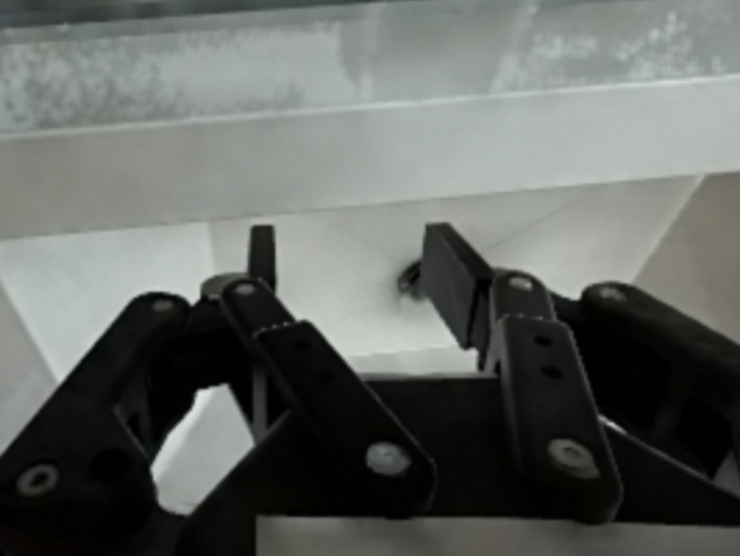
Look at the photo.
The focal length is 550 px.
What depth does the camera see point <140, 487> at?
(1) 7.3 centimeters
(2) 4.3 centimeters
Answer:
(1) 7.3 centimeters
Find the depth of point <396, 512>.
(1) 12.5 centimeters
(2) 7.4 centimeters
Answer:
(2) 7.4 centimeters
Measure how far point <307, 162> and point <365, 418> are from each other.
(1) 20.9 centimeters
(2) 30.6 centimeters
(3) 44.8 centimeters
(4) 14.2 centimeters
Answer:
(4) 14.2 centimeters
